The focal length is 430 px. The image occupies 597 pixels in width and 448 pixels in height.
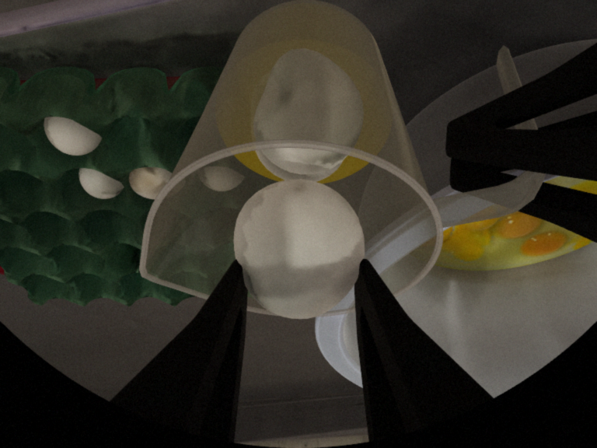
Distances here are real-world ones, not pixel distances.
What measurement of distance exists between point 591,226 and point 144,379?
12.9 centimetres

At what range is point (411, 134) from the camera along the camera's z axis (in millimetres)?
321

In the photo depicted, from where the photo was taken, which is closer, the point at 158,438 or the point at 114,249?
the point at 158,438

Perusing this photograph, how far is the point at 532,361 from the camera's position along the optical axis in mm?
478

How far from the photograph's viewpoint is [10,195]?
0.366 meters

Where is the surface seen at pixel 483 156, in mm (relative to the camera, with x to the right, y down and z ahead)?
(56, -20, 132)

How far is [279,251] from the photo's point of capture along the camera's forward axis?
0.121m

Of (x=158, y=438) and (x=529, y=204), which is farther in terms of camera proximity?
(x=529, y=204)

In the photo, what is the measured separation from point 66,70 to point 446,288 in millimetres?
437

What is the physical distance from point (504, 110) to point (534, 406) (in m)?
0.140

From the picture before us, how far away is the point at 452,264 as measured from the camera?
0.508 metres

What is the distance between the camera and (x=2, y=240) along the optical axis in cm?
41.2

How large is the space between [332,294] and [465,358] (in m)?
0.415

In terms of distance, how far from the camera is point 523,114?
136 millimetres

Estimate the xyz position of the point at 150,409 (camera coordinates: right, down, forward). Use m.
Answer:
(-0.027, 0.033, 0.078)

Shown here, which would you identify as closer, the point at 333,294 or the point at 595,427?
the point at 595,427

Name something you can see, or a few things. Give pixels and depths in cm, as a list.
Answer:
- white eggshell [305,252]: 12.1 cm

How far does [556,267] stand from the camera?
49.9 cm
